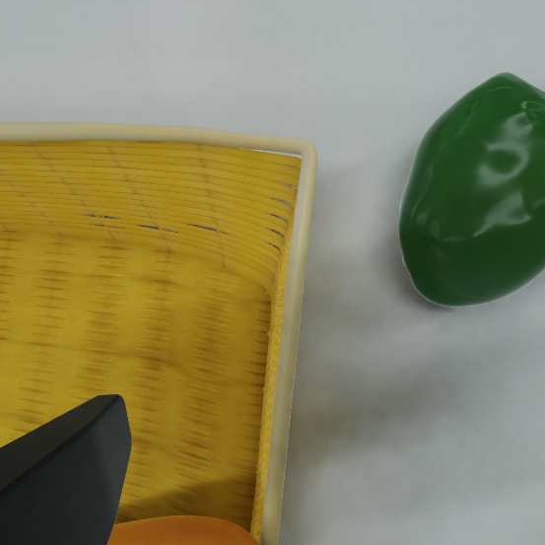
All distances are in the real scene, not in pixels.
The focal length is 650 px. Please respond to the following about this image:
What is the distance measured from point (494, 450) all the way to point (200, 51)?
10.61 inches

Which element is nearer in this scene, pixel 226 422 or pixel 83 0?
pixel 226 422

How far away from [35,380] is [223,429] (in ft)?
0.39

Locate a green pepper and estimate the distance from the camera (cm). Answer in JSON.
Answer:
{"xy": [474, 203], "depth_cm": 24.8}

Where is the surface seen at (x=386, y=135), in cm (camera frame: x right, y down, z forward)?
(5.9, -7.1, 33.7)

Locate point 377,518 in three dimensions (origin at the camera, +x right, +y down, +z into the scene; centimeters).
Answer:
(5.2, 12.2, 31.1)

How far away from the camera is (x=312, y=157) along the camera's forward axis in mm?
256

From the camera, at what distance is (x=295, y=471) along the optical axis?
32.8 centimetres

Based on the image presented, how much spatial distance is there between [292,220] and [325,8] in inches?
5.60

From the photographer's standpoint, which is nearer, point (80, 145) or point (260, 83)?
point (80, 145)

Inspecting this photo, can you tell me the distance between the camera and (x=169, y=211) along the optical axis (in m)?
0.33

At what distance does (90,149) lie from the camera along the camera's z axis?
0.30 metres

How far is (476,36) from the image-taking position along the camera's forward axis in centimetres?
32.9

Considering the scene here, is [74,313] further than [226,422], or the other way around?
[74,313]

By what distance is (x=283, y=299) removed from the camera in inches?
10.89

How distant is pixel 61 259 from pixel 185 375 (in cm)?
10.4

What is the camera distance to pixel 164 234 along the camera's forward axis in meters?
0.35

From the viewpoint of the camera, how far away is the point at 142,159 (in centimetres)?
29.9
